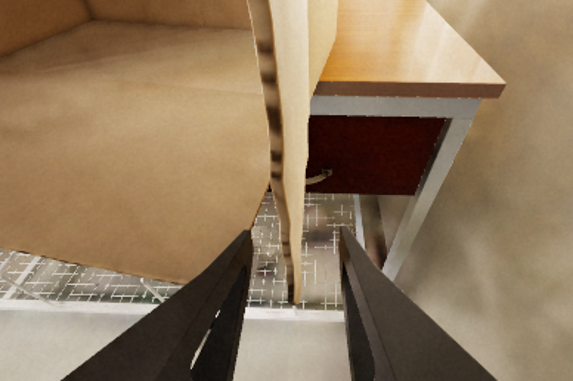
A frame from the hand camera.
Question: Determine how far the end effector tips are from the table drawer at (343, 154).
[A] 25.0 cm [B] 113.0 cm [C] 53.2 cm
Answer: A

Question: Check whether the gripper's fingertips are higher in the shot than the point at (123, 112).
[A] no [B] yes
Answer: A

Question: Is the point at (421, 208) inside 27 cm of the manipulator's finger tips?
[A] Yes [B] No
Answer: B

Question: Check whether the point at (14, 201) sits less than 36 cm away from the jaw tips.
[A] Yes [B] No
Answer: A

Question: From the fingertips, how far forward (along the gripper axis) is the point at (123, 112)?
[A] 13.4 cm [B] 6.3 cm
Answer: A

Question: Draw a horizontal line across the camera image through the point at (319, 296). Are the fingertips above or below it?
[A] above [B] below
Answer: A

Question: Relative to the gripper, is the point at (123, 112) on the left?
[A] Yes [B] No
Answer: A

